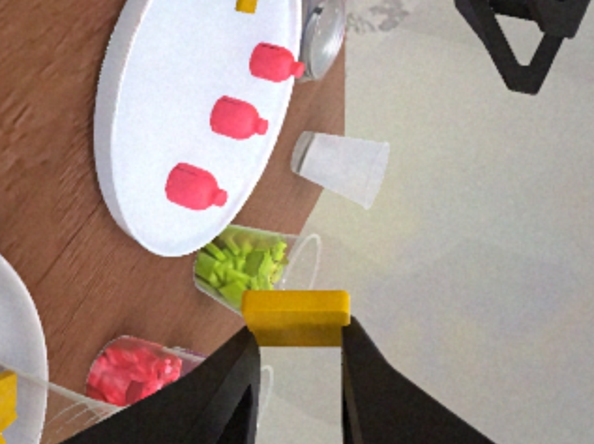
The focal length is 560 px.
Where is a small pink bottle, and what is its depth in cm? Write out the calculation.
Position in the image: (184, 182)
Endpoints: (167, 179), (226, 198)
Size in the image = √((226 - 167)² + (198 - 179)²) = 62 px
Actual size ≈ 4.1 cm
Distance from the camera = focal length · actual size / size in the image = 560 · 4.1 / 62 = 37.0 cm
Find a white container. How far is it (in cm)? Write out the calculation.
Position in the image: (364, 160)
Endpoints: (331, 191), (345, 136)
Size in the image = √((345 - 331)² + (191 - 136)²) = 57 px
Actual size ≈ 6.0 cm
Distance from the camera = focal length · actual size / size in the image = 560 · 6.0 / 57 = 58.9 cm
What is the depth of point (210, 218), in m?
0.433
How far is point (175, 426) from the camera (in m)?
0.073
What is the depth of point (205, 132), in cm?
38.5
